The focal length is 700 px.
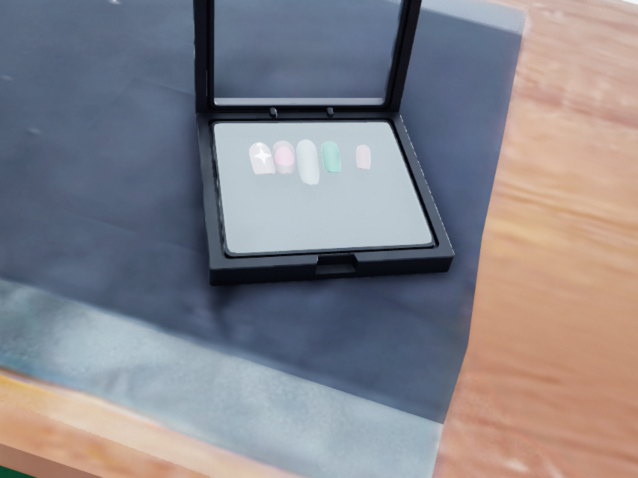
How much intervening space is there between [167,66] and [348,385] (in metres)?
0.192

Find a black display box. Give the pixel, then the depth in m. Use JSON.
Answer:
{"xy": [271, 72], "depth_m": 0.300}

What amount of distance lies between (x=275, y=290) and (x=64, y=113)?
13.3 cm

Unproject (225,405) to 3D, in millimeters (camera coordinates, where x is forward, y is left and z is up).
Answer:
(223, 30, -53)

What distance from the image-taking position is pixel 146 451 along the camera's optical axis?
21.0cm

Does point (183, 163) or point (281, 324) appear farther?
point (183, 163)

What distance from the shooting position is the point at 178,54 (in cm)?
35.0

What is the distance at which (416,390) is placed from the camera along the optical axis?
23.5 cm

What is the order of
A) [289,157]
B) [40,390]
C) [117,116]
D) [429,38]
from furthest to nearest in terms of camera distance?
1. [429,38]
2. [117,116]
3. [289,157]
4. [40,390]

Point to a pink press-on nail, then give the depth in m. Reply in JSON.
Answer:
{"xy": [282, 150], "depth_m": 0.291}

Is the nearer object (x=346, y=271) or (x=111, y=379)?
(x=111, y=379)

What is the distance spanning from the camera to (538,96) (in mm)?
365

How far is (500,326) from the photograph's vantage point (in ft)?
0.848

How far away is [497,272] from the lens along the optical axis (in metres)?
0.276

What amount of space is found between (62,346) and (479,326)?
0.146m

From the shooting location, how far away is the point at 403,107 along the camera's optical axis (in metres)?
0.343

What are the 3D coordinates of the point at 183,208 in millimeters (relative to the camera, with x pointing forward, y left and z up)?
(280, 54, 12)

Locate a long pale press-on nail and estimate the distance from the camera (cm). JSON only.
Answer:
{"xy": [312, 163], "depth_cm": 28.8}

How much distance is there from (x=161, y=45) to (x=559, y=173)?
0.206 meters

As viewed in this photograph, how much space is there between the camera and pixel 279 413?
0.733ft
